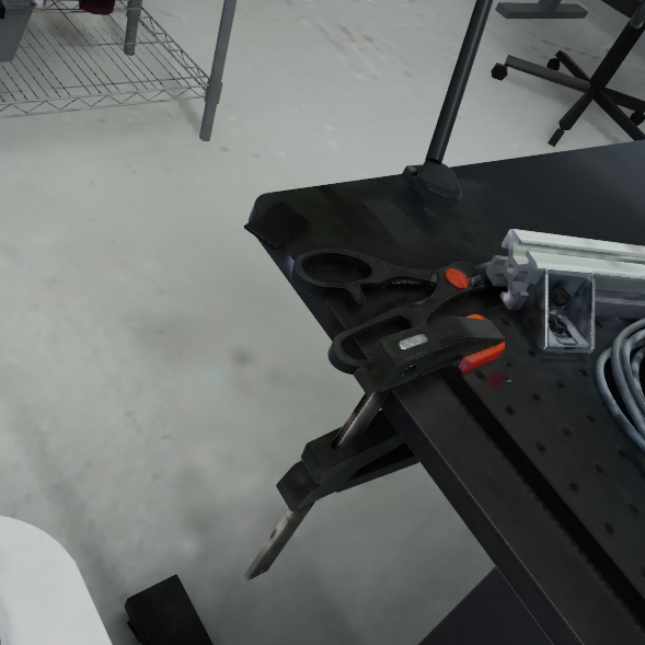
- Who is nearer to the camera, the surface at <480, 179> or the surface at <590, 361>? Use a full sentence.
- Comparing how far the surface at <480, 179> and the surface at <590, 361> are from the camera, the nearer is the surface at <590, 361>.
- Along the viewing direction, how far away is the scissors at <453, 276> (m)? Roughly is fine. Use a full sentence.
- By my estimate, the scissors at <453, 276> are 0.49 m from the camera.
- Let me know the depth of the surface at <320, 438>. Measure in m. Roughly is fine. Use a full sentence.
- The surface at <320, 438> appears at a camera distance of 0.44 m.
- what depth is the surface at <56, 572> at
Measure in m. Roughly is fine. Use a full sentence.
- In this image, the depth of the surface at <56, 572> is roughly 0.56 m.
- What's the camera's distance to the surface at <407, 245> (m)? Roughly is fine. Use a full sentence.
- The distance between the lens and the surface at <407, 245> is 0.52 m.
